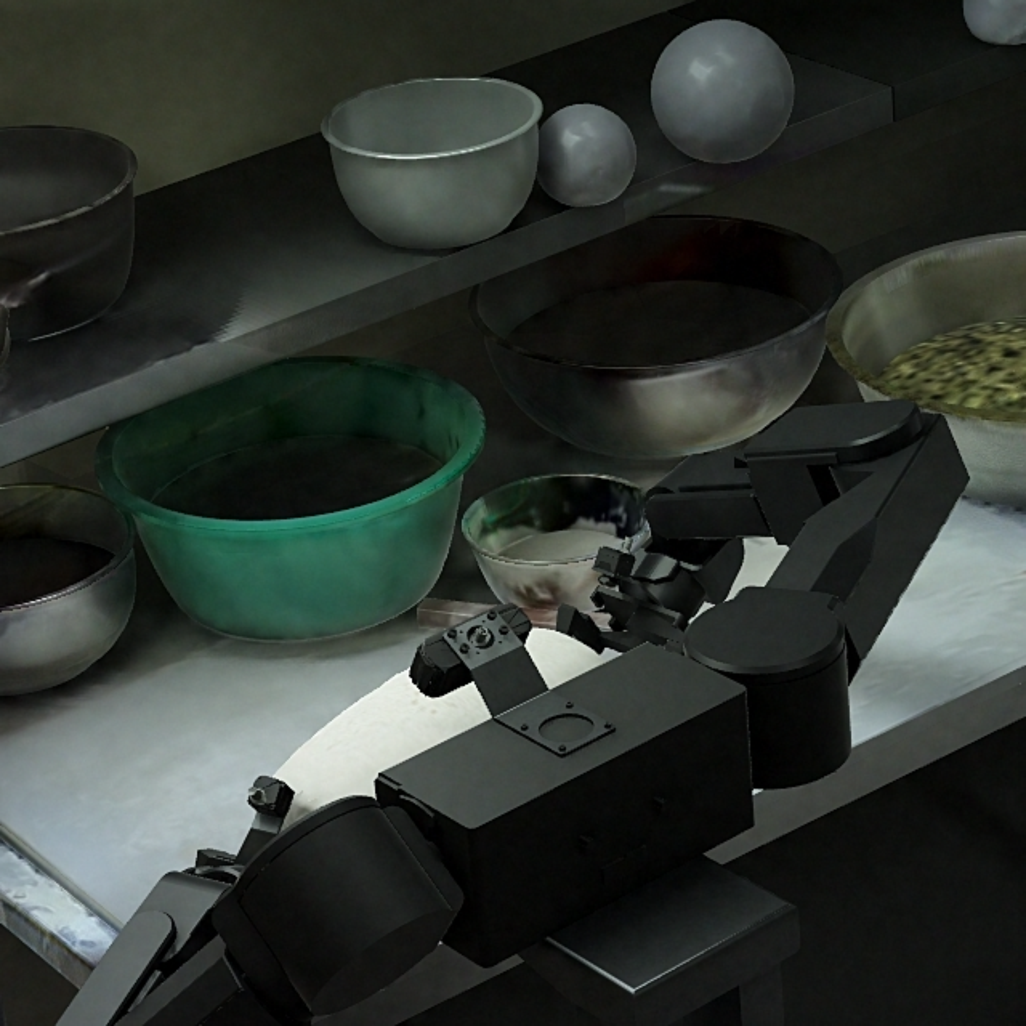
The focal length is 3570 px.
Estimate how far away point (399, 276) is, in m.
3.317
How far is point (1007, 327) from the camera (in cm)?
369.2
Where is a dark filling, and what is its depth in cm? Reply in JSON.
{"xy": [249, 475], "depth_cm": 350.3}
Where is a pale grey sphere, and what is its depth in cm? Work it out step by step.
Pixel: (731, 71)
Edges: (722, 19), (722, 163)
Size in the image = 163 - 19 = 144 px
Actual size ≈ 13.9 cm
Distance from the camera = focal length * actual size / size in the image = 3570 * 13.9 / 144 = 344.6 cm
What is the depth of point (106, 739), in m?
3.231
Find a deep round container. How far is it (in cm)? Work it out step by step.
Pixel: (462, 151)
Edges: (332, 161), (537, 161)
Size in the image = 537 - 332 = 205 px
Actual size ≈ 19.2 cm
Distance from the camera = focal length * actual size / size in the image = 3570 * 19.2 / 205 = 334.4 cm
